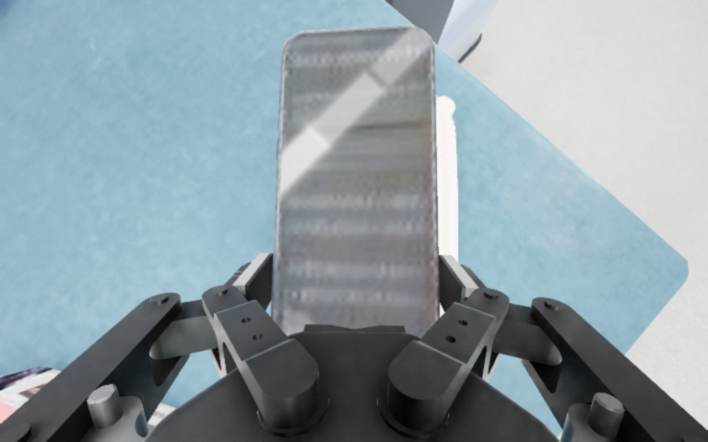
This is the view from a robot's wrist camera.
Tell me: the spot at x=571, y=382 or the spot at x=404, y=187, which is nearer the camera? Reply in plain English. The spot at x=571, y=382 is in front.
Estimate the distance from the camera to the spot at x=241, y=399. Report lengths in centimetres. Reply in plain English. Maybe 6.1 cm.
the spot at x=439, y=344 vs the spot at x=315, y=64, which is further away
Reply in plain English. The spot at x=315, y=64 sits farther back.
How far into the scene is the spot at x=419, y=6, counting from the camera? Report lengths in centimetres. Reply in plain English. Roughly 39.3 cm.
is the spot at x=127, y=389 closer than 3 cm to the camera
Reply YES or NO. NO
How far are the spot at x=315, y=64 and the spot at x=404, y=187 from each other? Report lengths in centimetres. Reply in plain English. Roughly 8.2 cm in a straight line.
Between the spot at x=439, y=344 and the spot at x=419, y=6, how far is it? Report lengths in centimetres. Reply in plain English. roughly 46.8 cm
